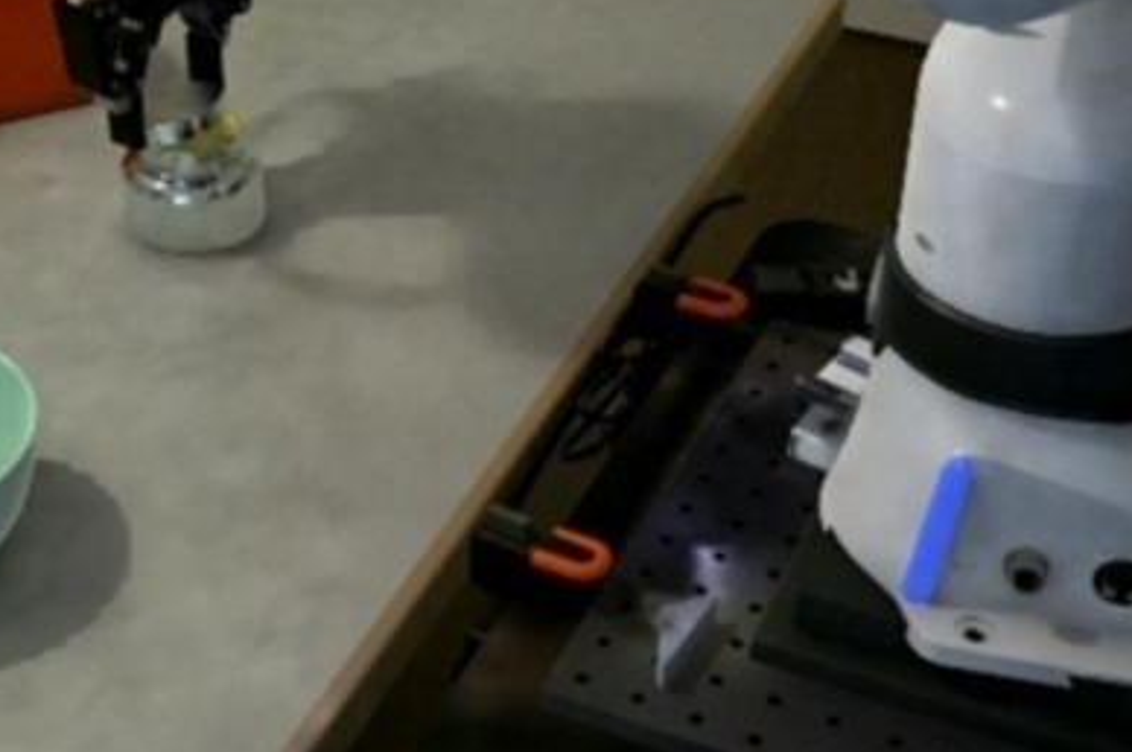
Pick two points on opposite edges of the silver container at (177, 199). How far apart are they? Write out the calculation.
Physical size ≈ 8.6 cm
Edges: (122, 221), (262, 168)
Apparent size = √((262 - 122)² + (221 - 168)²) = 150 px
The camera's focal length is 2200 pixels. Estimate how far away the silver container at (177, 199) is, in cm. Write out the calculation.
Distance = focal length · physical size / apparent size = 2200 · 8.6 / 150 = 126.1 cm
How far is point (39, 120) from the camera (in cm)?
137.8
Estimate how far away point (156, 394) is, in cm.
113.0
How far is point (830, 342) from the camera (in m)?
1.12
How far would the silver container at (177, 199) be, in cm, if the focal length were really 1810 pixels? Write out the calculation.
Distance = focal length · physical size / apparent size = 1810 · 8.6 / 150 = 103.8 cm
